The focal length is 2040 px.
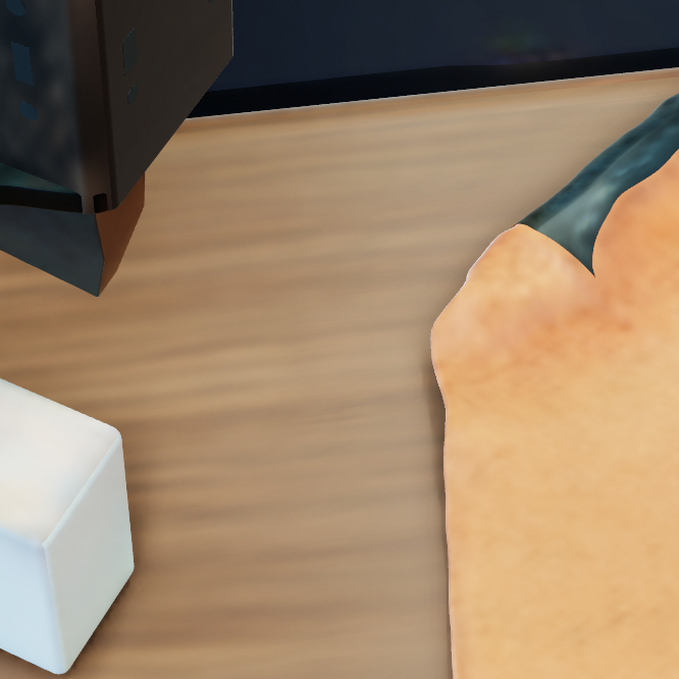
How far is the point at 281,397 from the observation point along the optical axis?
31.7cm

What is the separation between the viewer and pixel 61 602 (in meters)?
0.270

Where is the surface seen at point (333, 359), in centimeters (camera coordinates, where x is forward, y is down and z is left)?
(32.2, 0.3, 0.1)

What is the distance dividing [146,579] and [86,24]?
0.136m

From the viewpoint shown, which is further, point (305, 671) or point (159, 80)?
point (305, 671)

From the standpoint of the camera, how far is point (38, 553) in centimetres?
25.9

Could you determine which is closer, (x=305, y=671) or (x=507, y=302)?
(x=305, y=671)

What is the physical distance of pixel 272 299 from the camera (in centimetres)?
32.9

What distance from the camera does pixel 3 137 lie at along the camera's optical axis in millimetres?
190

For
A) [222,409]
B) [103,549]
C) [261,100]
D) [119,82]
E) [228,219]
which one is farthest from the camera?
[261,100]

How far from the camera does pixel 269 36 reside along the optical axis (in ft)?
1.426

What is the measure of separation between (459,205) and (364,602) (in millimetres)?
79

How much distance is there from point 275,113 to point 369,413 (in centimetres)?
6.7

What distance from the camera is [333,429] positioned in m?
0.313

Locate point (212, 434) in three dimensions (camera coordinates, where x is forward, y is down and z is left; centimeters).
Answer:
(31.2, 1.5, 1.9)

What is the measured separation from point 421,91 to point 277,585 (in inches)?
6.59

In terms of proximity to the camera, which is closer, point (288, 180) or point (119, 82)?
point (119, 82)

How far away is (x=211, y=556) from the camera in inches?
11.74

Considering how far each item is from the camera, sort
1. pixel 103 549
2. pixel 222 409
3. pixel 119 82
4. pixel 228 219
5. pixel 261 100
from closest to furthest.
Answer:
pixel 119 82 < pixel 103 549 < pixel 222 409 < pixel 228 219 < pixel 261 100

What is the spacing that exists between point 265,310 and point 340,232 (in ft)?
0.068

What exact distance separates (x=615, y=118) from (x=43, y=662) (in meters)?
0.142

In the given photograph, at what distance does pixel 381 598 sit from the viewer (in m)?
0.295

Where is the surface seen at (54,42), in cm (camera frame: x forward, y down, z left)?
(17.7, -2.6, 2.5)
